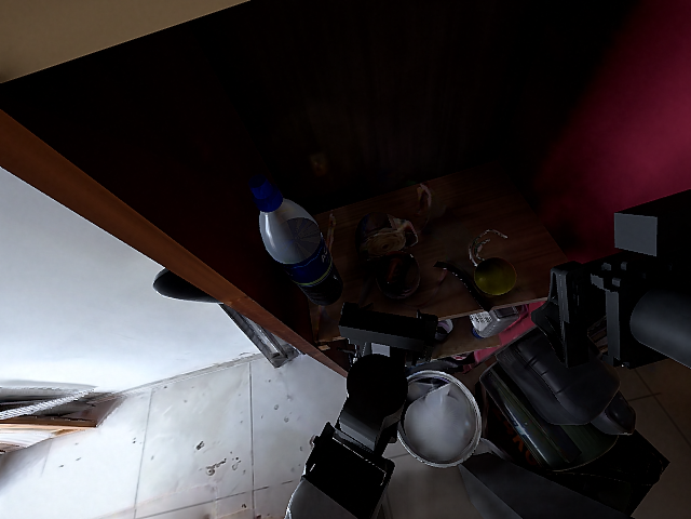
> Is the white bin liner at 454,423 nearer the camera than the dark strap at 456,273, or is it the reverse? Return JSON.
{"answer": "dark strap"}
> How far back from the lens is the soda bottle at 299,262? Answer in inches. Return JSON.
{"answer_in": 14.0}
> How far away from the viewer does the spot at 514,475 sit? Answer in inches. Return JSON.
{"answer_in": 30.6}
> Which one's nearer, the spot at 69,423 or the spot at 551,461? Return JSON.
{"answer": "spot at 551,461"}
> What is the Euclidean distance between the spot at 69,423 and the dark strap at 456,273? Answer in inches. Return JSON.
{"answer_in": 82.6}
